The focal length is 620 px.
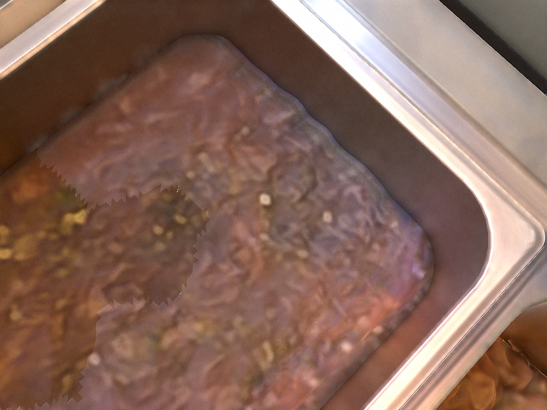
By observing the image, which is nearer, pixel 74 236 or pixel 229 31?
pixel 74 236

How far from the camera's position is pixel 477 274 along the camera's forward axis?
0.39 m

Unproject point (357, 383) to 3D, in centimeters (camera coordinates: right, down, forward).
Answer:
(5.6, 12.0, 41.7)

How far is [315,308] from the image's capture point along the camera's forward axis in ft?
1.53

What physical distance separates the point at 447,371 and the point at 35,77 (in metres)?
0.32

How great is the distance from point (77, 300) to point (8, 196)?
0.10 m

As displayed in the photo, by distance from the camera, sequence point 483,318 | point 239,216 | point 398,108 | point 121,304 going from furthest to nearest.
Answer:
point 239,216, point 121,304, point 398,108, point 483,318

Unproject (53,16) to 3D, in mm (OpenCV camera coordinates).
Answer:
(-143, -122, 403)

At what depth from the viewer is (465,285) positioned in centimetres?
39.5

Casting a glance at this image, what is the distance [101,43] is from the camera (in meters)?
0.45

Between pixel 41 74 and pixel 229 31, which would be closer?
pixel 41 74

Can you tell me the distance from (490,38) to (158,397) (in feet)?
2.90

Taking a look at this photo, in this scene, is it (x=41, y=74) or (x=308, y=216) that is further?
(x=308, y=216)

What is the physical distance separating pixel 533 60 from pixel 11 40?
883 mm

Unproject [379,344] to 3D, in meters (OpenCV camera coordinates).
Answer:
(0.079, 0.104, 0.462)

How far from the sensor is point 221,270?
0.46m

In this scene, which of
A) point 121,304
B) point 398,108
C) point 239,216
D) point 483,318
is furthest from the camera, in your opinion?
point 239,216

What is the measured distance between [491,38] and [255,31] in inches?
28.55

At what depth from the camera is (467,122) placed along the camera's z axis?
0.40 m

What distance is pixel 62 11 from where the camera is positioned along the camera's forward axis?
405mm

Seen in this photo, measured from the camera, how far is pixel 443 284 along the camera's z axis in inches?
17.51

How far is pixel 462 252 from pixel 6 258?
1.084 feet

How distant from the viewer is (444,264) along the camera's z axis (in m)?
0.46
